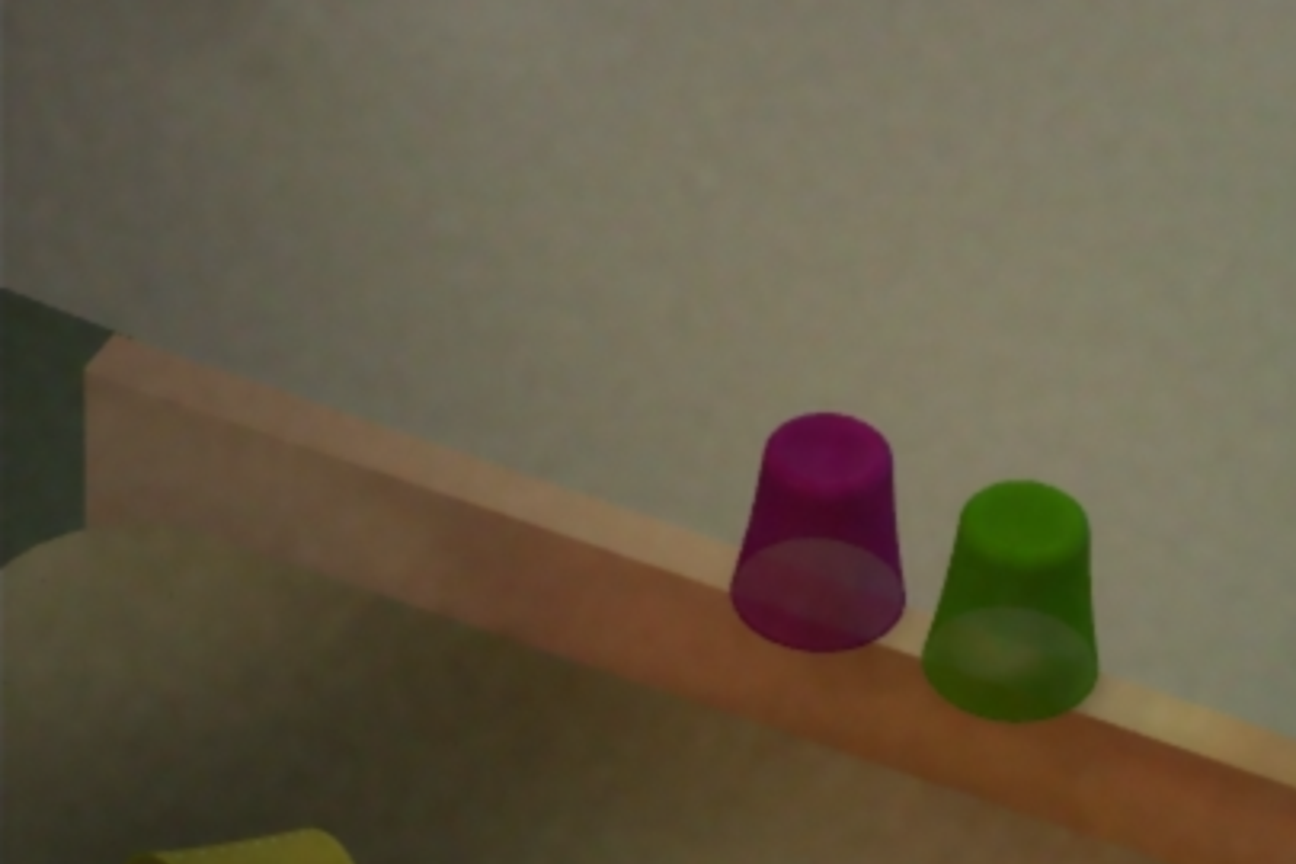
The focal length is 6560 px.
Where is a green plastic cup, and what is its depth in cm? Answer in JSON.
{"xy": [1009, 670], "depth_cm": 280.5}
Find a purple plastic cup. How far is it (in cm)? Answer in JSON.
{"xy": [833, 536], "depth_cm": 281.1}
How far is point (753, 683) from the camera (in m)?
2.899
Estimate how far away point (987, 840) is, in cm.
285.2
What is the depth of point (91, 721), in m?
2.859
